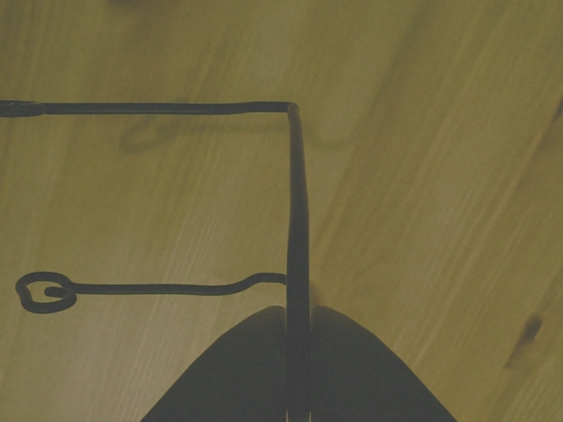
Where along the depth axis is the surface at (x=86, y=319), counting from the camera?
about 31.2 centimeters
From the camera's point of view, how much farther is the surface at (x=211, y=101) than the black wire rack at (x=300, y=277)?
about 18.0 centimeters
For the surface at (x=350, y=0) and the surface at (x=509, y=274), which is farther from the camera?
the surface at (x=509, y=274)
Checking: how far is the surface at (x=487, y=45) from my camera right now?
about 27.0 centimeters
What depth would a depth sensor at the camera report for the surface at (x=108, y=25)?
about 26.7 centimeters
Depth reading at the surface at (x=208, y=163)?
about 28.6 centimeters
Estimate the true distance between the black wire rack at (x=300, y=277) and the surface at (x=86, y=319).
about 25.0 centimeters
